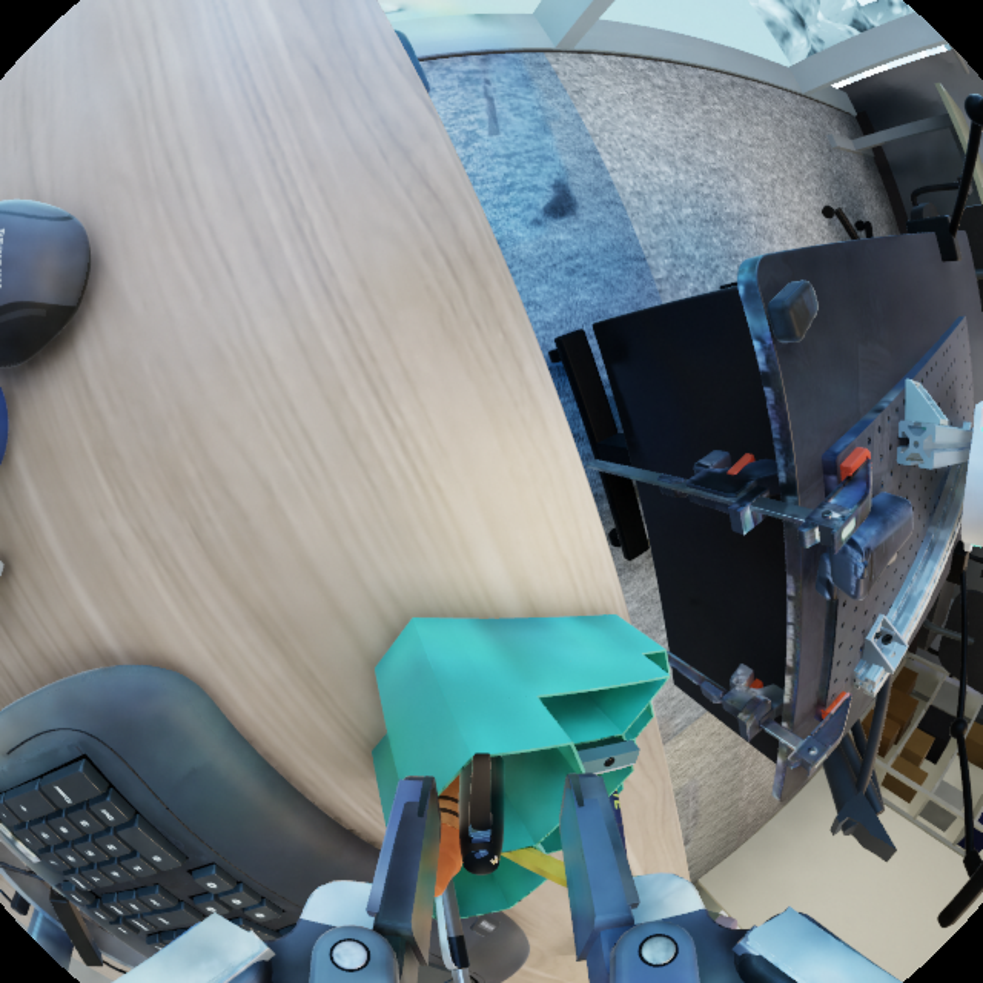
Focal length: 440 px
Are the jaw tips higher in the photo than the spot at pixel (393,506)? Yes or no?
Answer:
no
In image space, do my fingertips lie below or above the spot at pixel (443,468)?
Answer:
below
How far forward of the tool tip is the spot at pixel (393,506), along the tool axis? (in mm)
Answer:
100
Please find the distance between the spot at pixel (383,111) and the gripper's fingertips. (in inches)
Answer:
9
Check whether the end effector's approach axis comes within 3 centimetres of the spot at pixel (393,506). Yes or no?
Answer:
no
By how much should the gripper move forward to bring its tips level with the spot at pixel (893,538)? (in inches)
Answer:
6
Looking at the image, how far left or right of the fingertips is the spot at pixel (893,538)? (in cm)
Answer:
30 to the right
